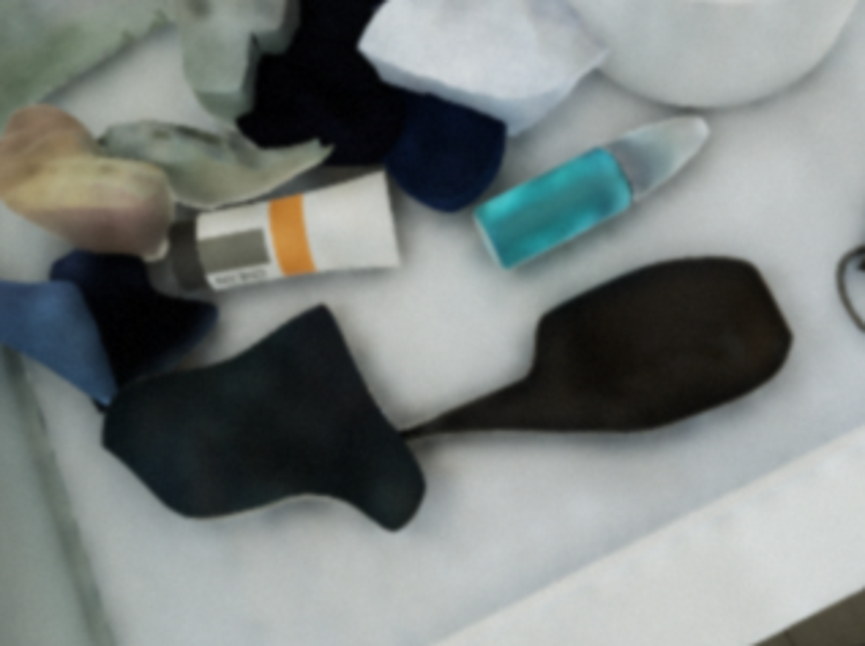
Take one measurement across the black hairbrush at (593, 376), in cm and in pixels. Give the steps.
True size ≈ 5.0 cm
Opposite edges: (564, 300), (614, 432)
Size in pixels = √((614 - 564)² + (432 - 300)²) = 141 px
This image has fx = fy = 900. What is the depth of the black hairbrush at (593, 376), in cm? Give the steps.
Depth = focal length × true size / size in pixels = 900 × 5.0 / 141 = 31.9 cm
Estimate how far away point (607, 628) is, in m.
0.14
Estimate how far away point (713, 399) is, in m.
0.30
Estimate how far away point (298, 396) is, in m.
0.32
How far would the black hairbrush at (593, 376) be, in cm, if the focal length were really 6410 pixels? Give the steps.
Depth = focal length × true size / size in pixels = 6410 × 5.0 / 141 = 227.3 cm
